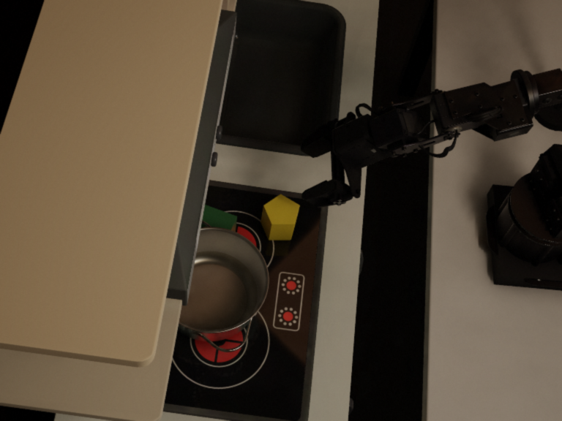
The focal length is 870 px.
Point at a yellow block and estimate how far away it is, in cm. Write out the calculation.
Location: (281, 220)
Edges: (273, 240), (284, 195)
Size in pixels = √((284 − 273)² + (240 − 195)²) = 46 px
Physical size ≈ 5.3 cm
Depth = focal length × physical size ÷ size in pixels = 870 × 5.3 ÷ 46 = 100.2 cm
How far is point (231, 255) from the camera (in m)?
0.951
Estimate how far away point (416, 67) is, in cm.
172.0
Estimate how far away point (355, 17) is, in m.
1.159
